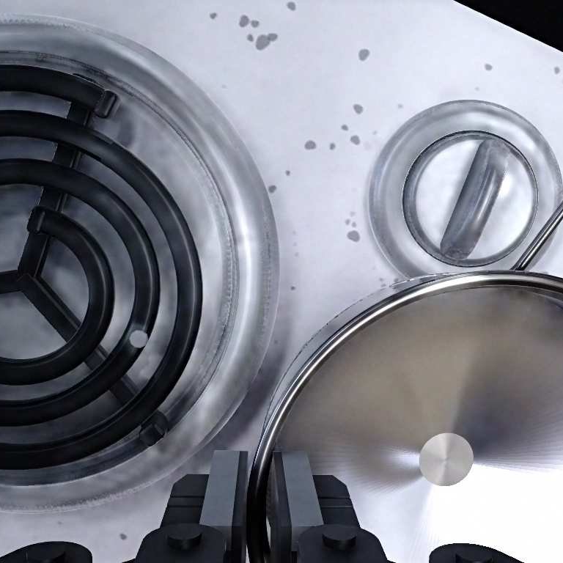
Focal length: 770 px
What's the grasp width for the dial at (479, 207), in inches? Format: JSON
Answer:
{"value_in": 1.4}
Camera-to-dial at (479, 207) range, in inches? Format: JSON
Answer:
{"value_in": 7.6}
